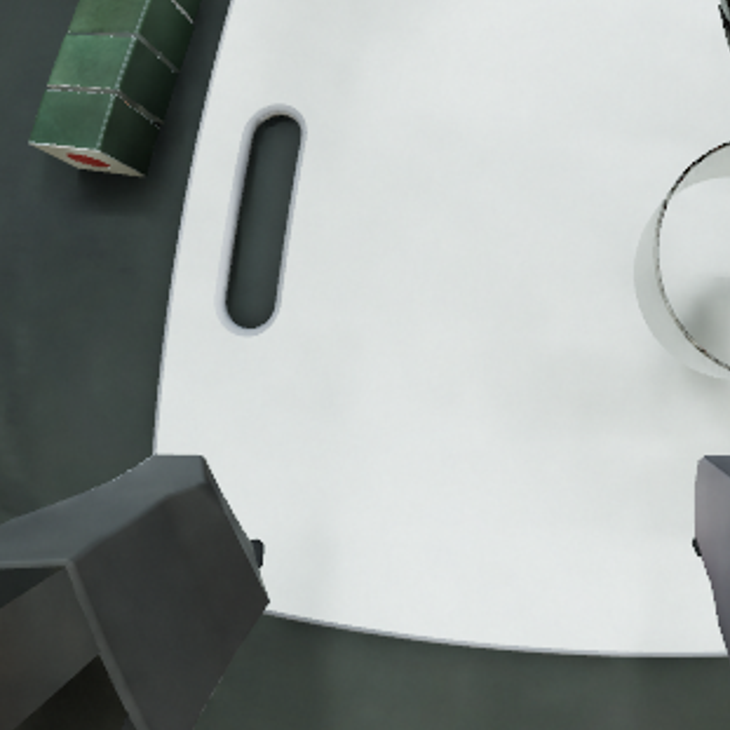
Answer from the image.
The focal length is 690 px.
Estimate the camera's range to the green block located at (123, 130).
a: 373 millimeters
b: 147 millimeters
c: 234 millimeters
d: 594 millimeters
=> c
Estimate the camera's range to pixel (233, 705).
a: 57 millimeters
b: 249 millimeters
c: 119 millimeters
=> b
Estimate the camera's range to pixel (64, 134).
a: 116 millimeters
b: 228 millimeters
c: 446 millimeters
=> b
Estimate the camera's range to pixel (395, 151).
a: 350 millimeters
b: 228 millimeters
c: 539 millimeters
=> b
Estimate the camera's range to pixel (62, 3).
a: 478 millimeters
b: 277 millimeters
=> b
Estimate the camera's range to pixel (693, 402).
a: 401 millimeters
b: 103 millimeters
c: 203 millimeters
=> c
